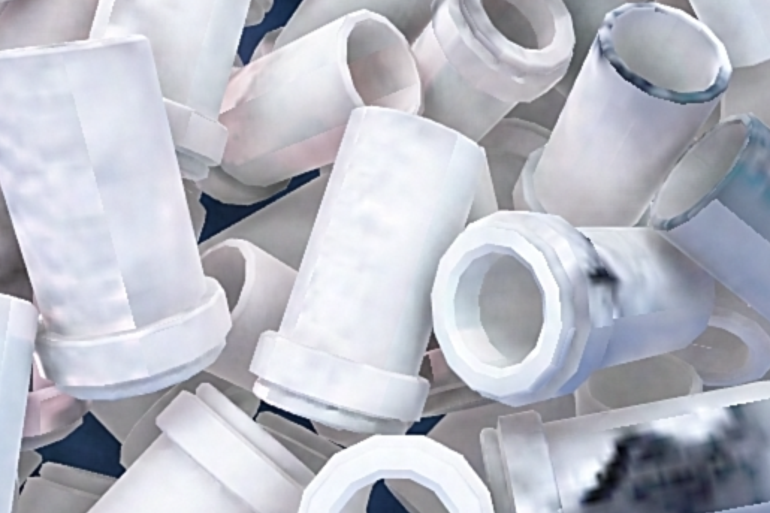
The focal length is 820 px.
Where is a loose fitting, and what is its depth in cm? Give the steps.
Pixel: (109, 302)
Endpoints: (61, 43), (146, 393)
Apparent size = sqrt((146 - 61)**2 + (393 - 43)**2) = 360 px
Actual size ~ 5.0 cm
Distance from the camera = focal length * actual size / apparent size = 820 * 5.0 / 360 = 11.4 cm
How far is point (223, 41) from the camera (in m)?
0.147
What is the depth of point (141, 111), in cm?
11.6
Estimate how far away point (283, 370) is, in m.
0.126
